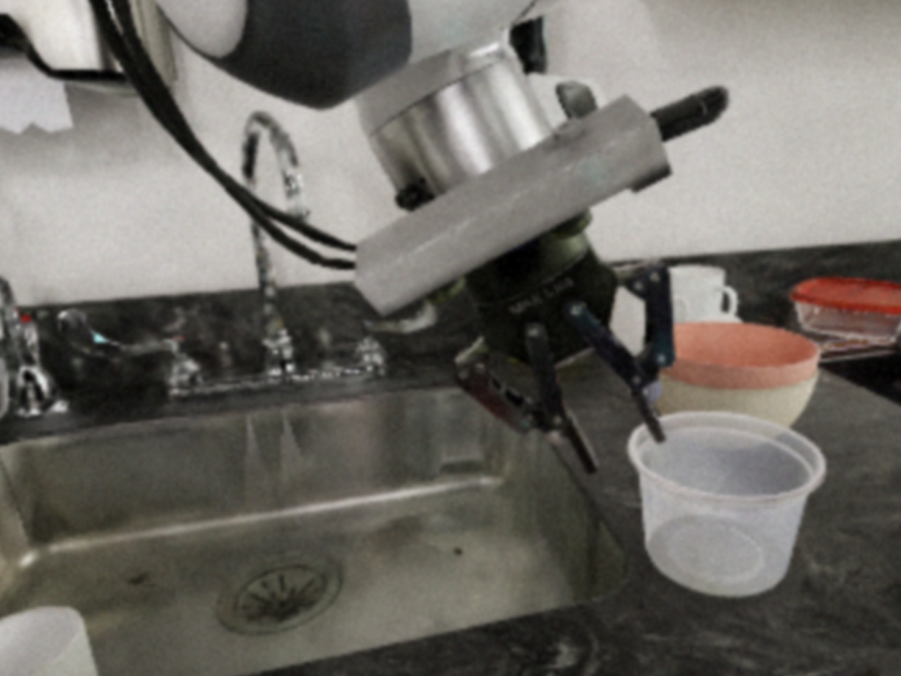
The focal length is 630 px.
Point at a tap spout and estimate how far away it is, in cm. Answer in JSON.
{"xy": [248, 162], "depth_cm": 64.9}
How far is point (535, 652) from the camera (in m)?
0.341
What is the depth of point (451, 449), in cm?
74.7
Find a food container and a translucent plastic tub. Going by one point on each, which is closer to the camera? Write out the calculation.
Food container: at (849, 324), depth ≈ 83.0 cm
Translucent plastic tub: at (743, 477), depth ≈ 44.3 cm
Depths: 44.3 < 83.0
Closer: translucent plastic tub
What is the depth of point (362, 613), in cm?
58.2
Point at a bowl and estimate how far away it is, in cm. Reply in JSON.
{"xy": [696, 351], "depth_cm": 62.5}
